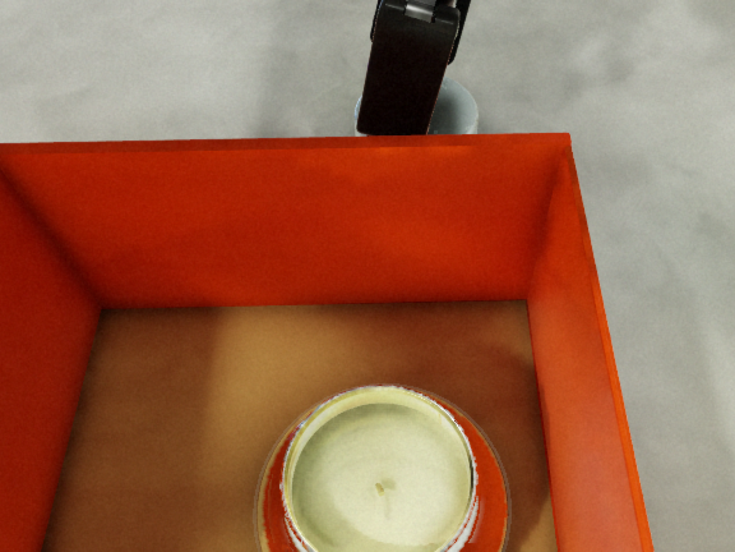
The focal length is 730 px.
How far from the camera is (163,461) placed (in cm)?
28.4

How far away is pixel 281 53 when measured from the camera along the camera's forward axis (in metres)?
0.419

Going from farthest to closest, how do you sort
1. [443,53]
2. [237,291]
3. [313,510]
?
[237,291] → [443,53] → [313,510]

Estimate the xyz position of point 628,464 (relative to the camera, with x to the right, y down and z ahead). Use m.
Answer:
(0.064, 0.046, 0.176)

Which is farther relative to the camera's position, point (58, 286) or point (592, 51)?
point (592, 51)

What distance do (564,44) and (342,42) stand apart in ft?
0.419

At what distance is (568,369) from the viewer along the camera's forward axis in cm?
23.7

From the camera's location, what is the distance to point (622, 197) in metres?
0.348

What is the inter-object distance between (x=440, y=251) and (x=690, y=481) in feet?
0.424

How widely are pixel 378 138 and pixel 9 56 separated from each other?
29.3cm

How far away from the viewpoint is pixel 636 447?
0.279 m

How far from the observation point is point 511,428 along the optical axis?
0.283 m

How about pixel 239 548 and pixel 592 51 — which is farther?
pixel 592 51

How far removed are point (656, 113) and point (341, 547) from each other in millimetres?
282

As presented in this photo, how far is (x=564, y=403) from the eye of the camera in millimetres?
245

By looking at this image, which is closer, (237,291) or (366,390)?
(366,390)

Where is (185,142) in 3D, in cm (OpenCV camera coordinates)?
(-6.0, -4.4, 24.3)

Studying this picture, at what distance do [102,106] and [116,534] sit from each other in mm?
234

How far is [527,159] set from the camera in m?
0.240

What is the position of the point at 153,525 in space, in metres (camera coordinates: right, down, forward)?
(-0.078, 0.092, 0.270)

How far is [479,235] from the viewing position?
0.907 feet

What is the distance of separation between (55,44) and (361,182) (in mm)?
275

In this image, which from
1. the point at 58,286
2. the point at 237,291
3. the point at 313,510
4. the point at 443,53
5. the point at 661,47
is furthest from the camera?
the point at 661,47
